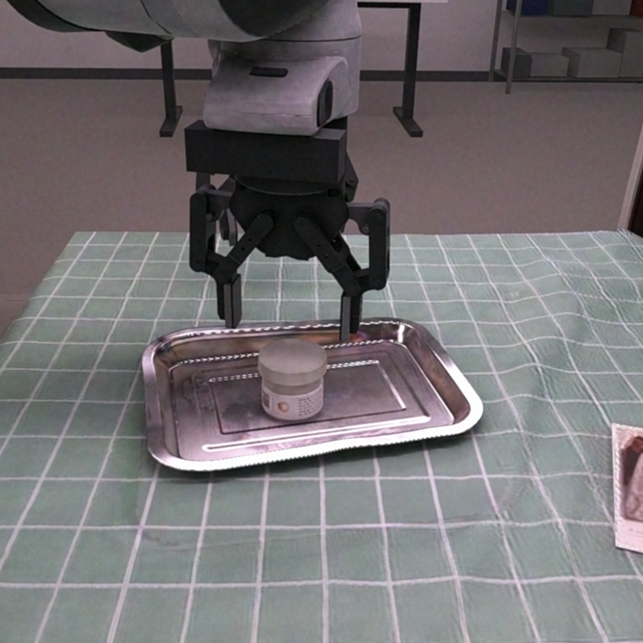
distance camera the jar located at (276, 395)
0.577 meters.
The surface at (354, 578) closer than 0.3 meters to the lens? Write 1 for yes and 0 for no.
0
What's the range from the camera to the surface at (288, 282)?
0.820 meters.
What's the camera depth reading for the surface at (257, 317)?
0.748 meters.
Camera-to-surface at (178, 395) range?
0.619 meters.
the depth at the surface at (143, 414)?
0.597 meters.
